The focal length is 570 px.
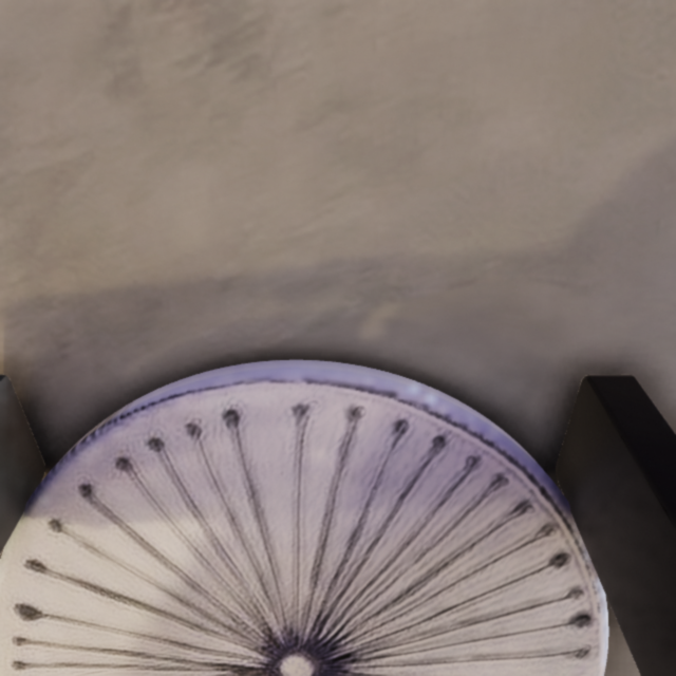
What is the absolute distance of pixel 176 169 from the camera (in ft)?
0.274

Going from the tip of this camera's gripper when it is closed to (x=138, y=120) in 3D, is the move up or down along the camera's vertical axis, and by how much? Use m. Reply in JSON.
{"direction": "up", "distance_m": 0.037}

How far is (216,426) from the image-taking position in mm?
85

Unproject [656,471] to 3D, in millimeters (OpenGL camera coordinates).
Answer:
(38, -16, -68)

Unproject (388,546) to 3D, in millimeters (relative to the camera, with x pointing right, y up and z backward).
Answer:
(8, -33, -90)

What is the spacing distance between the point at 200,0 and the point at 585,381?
76 mm

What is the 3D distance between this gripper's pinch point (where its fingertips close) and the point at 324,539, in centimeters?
2.8

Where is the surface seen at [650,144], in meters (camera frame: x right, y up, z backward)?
(0.045, 0.028, -0.083)

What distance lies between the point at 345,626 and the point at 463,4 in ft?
0.313

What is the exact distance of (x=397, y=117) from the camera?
3.22 inches

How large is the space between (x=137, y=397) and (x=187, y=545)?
0.081ft

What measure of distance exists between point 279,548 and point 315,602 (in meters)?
0.011

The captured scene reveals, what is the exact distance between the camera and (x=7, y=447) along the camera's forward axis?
0.084m

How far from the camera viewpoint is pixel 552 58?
0.080m

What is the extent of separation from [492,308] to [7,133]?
0.076m

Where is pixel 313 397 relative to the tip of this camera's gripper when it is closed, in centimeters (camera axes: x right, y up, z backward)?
(0.2, -0.2, 1.8)

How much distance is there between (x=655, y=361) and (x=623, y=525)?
1.21 inches

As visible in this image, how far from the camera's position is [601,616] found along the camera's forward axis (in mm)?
93

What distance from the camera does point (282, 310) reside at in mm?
89

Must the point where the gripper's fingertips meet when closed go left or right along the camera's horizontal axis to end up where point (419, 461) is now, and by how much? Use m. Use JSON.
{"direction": "right", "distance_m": 0.018}

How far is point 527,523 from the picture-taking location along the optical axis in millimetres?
89

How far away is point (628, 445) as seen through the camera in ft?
0.235
